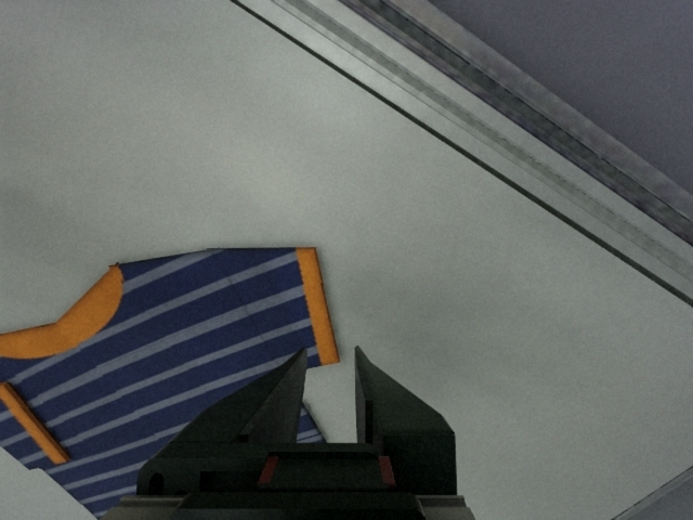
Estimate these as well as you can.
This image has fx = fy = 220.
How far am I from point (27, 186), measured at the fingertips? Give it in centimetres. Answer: 24.9
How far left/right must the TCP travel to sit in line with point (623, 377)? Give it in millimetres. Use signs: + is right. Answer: 244
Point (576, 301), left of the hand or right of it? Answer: right
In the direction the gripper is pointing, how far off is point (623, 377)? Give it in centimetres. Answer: 4.9
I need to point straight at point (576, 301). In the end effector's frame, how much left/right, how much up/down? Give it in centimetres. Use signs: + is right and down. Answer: 18.6, -3.9
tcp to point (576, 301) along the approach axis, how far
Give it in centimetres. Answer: 2.7
